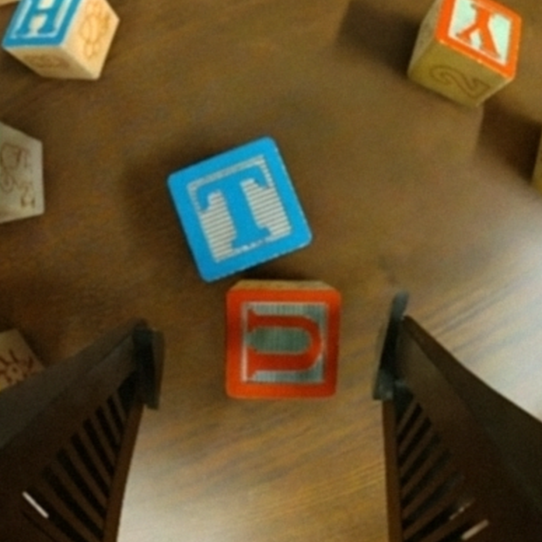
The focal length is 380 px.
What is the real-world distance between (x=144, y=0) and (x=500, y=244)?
6.76 inches

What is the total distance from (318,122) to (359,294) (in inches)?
2.40

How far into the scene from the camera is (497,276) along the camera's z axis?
127 mm

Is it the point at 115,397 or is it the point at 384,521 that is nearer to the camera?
the point at 115,397

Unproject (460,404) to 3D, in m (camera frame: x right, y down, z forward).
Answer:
(0.030, 0.022, 0.054)

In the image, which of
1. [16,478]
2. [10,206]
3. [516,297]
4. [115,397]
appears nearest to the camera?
[16,478]

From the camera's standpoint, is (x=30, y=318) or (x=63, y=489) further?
(x=30, y=318)

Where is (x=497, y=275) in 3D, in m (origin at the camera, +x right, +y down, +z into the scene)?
(0.085, 0.003, 0.127)

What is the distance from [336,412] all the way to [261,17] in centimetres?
15.0

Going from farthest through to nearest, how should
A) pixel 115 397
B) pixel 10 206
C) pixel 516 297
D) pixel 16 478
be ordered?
pixel 516 297
pixel 10 206
pixel 115 397
pixel 16 478

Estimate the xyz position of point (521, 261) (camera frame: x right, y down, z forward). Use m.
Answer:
(0.097, -0.002, 0.126)

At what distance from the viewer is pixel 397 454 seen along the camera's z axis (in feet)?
0.257

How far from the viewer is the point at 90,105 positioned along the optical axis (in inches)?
4.94

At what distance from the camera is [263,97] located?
12.5 centimetres

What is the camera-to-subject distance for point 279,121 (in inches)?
4.92

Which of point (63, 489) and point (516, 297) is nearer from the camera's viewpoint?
point (63, 489)

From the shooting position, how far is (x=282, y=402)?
0.130m

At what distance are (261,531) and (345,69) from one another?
184 millimetres

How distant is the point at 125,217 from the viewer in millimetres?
128

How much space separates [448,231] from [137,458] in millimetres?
145

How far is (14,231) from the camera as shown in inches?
5.07

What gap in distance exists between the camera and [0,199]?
100mm

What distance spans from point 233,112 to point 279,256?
53 mm
